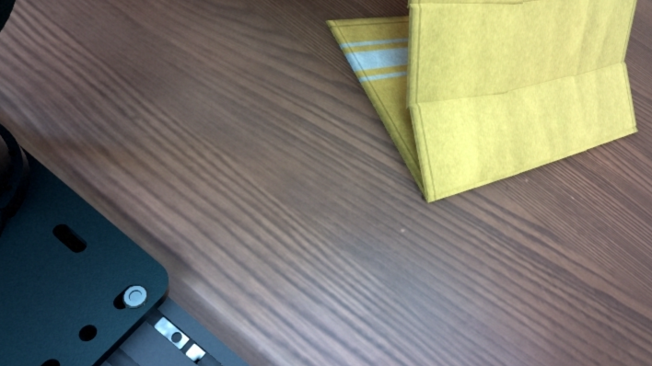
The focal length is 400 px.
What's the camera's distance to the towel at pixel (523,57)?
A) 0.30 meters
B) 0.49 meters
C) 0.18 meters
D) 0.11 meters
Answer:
A) 0.30 meters
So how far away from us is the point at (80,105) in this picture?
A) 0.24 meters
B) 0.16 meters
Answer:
A) 0.24 meters
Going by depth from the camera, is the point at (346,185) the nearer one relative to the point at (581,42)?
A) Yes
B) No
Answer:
A) Yes
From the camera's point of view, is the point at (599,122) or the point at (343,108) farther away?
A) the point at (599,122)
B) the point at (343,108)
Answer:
A) the point at (599,122)
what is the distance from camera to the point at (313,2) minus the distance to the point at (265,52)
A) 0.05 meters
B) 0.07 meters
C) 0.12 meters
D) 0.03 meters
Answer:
A) 0.05 meters
